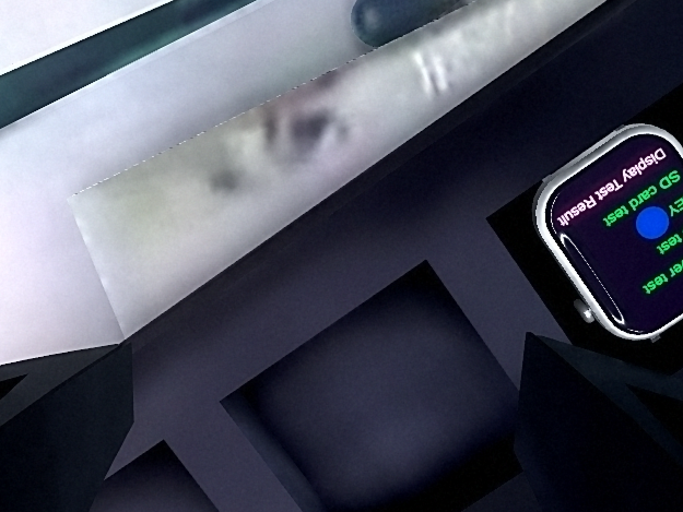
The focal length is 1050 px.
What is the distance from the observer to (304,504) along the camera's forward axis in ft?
0.801

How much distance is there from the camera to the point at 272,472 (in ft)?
0.778

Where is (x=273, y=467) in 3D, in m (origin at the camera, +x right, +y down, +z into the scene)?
(-0.016, 0.049, 0.240)

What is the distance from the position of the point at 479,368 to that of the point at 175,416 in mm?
75

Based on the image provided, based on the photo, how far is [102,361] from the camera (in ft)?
0.368

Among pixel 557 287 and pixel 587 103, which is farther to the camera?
pixel 557 287

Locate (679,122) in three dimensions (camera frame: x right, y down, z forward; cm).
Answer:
(7.8, -3.1, 24.7)

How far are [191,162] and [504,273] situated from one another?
81 millimetres

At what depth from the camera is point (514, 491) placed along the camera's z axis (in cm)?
24.0

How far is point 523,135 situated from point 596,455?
0.430 feet

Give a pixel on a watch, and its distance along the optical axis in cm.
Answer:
(649, 228), 23.9 cm

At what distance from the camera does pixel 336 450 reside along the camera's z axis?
0.852 feet

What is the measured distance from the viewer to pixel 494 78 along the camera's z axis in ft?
0.833

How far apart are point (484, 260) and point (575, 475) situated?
0.124 metres

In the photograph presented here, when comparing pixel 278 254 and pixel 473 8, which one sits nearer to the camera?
pixel 278 254

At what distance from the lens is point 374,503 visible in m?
0.263

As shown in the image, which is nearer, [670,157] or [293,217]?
[670,157]

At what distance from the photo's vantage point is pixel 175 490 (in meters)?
0.260
